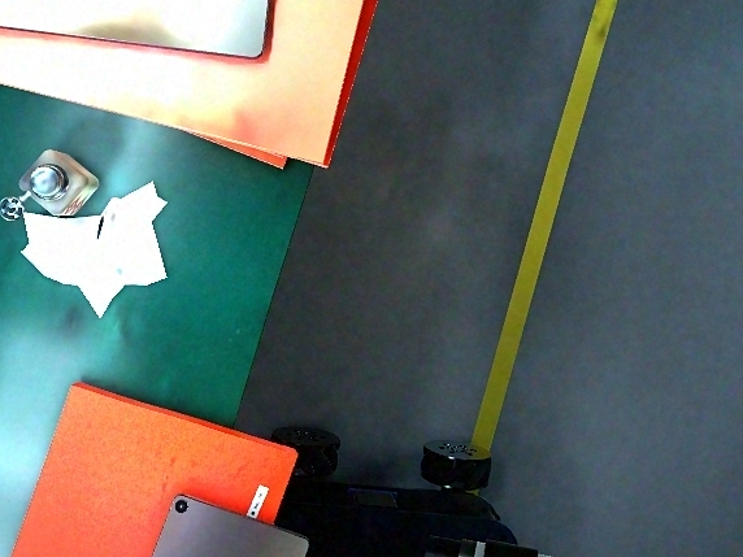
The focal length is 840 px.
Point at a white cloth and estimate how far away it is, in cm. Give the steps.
Pixel: (130, 236)
Endpoints: (39, 271), (157, 242)
Size in pixels = sqrt((157 - 39)^2 + (271 - 242)^2) = 122 px
Actual size ≈ 13.8 cm
Distance = focal length * actual size / size in pixels = 840 * 13.8 / 122 = 95.0 cm
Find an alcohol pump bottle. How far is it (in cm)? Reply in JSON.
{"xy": [79, 187], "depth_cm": 90.9}
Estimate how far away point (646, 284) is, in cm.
183.4
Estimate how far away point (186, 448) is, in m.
0.97
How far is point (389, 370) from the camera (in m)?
1.78
